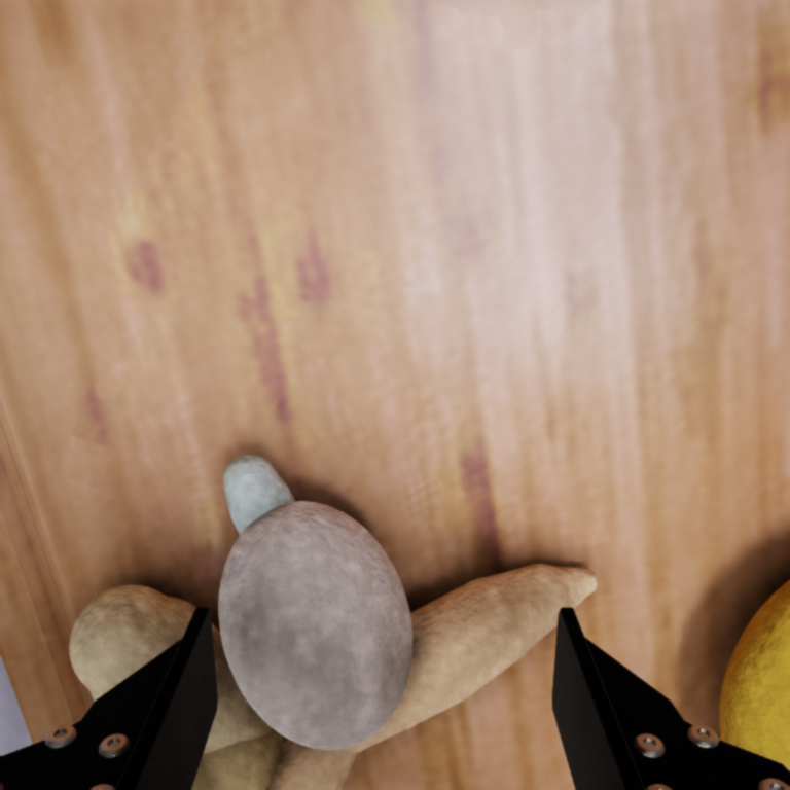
How far do you have to raise or lower the gripper, in its own frame, to point straight at point [662, 192]? Answer: Up by 84 mm
After a 30 mm push forward along its pointing axis, is the end effector still shy of point [636, 2]? True or false? Answer: True
If the end effector should aim straight at point [636, 2], what in-plane move is needed? Answer: Right by 51 mm and up by 122 mm
Lateral offset, tool tip to point [662, 192]? Answer: Right by 61 mm
Report the horizontal and vertical correction that brings the gripper in line with point [761, 173]. Answer: Right by 82 mm and up by 88 mm
please estimate depth for point [761, 173] Answer: 164 mm
camera to point [662, 192] distance pls Answer: 166 mm
